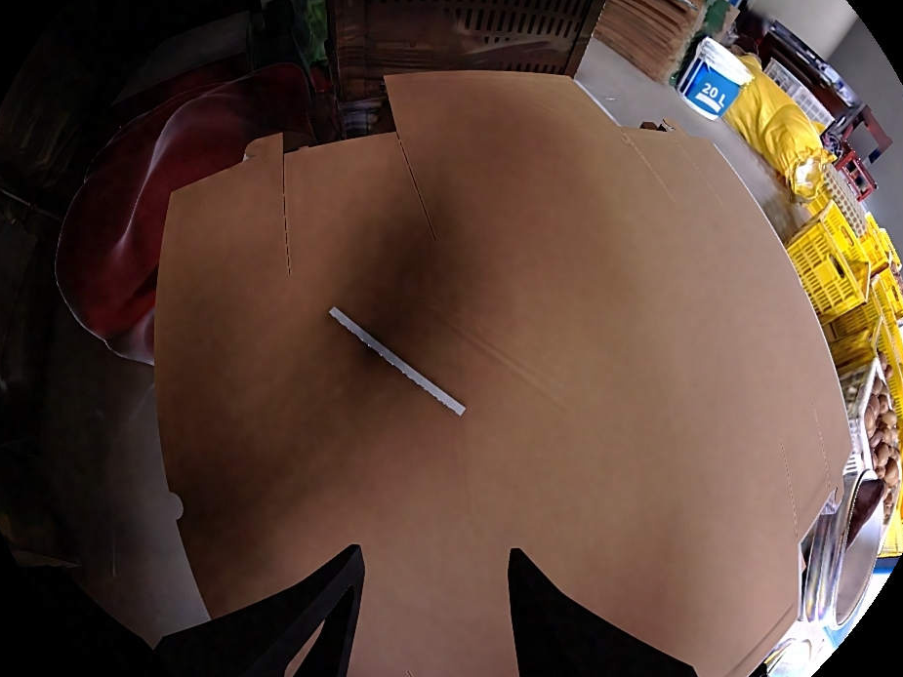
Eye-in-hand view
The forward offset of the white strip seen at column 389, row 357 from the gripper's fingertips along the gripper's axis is 14.8 cm.
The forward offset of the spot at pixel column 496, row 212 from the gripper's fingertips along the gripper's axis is 23.0 cm.
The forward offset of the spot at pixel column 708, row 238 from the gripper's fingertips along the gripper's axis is 27.5 cm.
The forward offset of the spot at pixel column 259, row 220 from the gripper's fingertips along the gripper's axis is 19.3 cm.
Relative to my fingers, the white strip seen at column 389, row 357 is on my left.
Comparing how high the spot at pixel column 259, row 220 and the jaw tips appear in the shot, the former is higher.
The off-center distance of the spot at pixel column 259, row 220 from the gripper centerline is 17.0 cm to the left.
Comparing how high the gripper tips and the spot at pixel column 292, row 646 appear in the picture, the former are higher.
